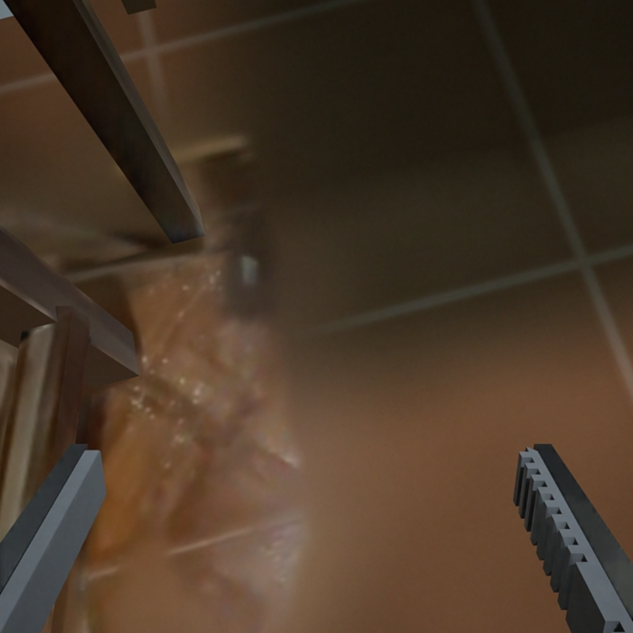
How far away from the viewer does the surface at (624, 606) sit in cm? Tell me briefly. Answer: It's about 9.9 centimetres away.
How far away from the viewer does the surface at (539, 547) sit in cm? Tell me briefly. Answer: It's about 12.5 centimetres away.
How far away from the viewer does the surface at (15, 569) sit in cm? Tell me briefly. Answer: It's about 10.6 centimetres away.
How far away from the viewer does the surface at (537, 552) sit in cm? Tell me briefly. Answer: It's about 12.6 centimetres away.
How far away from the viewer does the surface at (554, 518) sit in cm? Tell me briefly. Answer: It's about 11.8 centimetres away.
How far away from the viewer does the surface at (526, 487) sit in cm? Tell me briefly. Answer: It's about 13.3 centimetres away.
